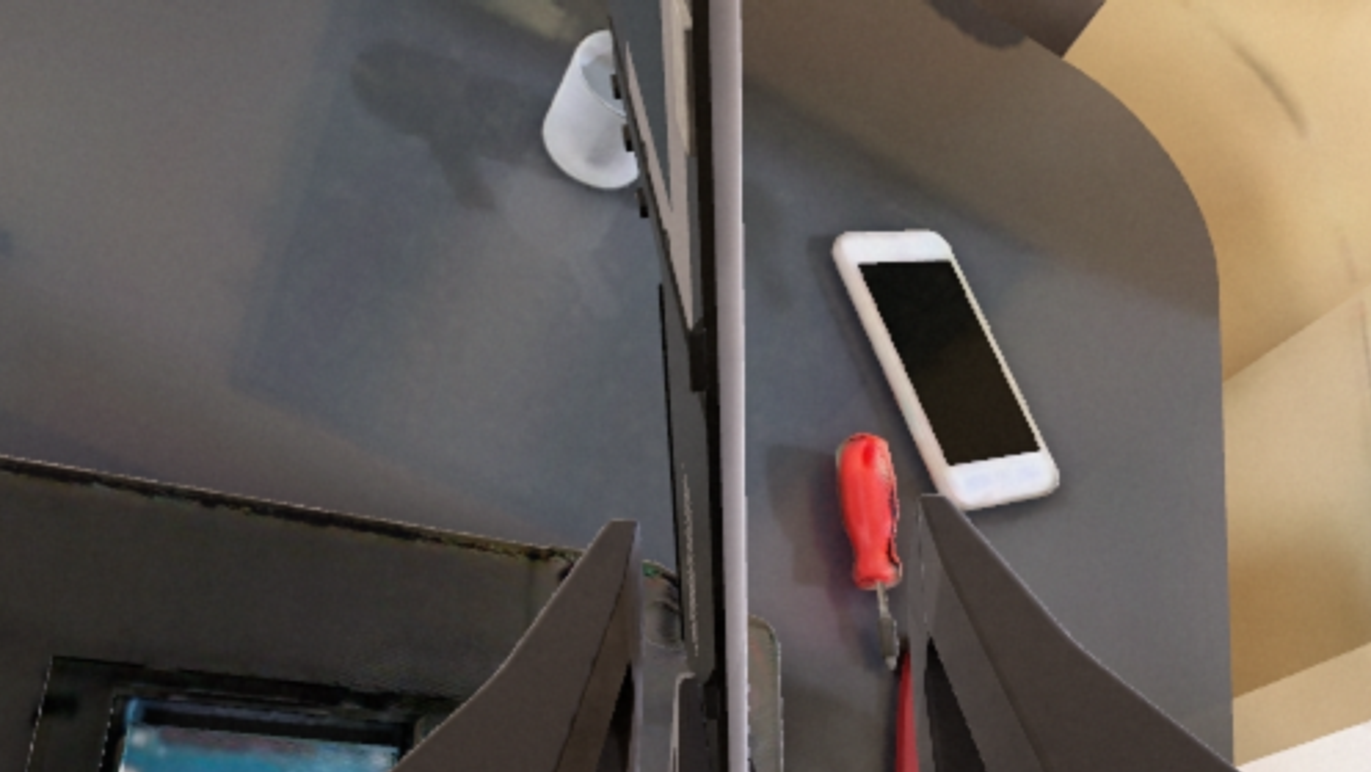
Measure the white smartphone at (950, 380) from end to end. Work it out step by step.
Actual span ≈ 14.5 cm
Endpoints: (881, 232), (1007, 501)
Span in pixels = √((1007 − 881)² + (501 − 232)²) = 297 px
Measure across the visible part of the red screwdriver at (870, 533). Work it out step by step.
Actual span ≈ 9.4 cm
Endpoints: (860, 433), (883, 658)
Span in pixels = √((883 − 860)² + (658 − 433)²) = 226 px
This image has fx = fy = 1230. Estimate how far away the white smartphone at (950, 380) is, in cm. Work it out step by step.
Depth = focal length × actual span ÷ span in pixels = 1230 × 14.5 ÷ 297 = 60.1 cm
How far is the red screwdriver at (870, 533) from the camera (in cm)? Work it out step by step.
Depth = focal length × actual span ÷ span in pixels = 1230 × 9.4 ÷ 226 = 51.2 cm
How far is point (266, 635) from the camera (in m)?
0.342
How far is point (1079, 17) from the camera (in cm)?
99.3
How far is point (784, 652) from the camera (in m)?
0.473
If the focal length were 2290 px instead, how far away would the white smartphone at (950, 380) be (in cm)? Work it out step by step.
Depth = focal length × actual span ÷ span in pixels = 2290 × 14.5 ÷ 297 = 111.8 cm
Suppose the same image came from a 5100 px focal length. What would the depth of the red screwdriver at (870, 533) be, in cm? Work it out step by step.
Depth = focal length × actual span ÷ span in pixels = 5100 × 9.4 ÷ 226 = 212.1 cm
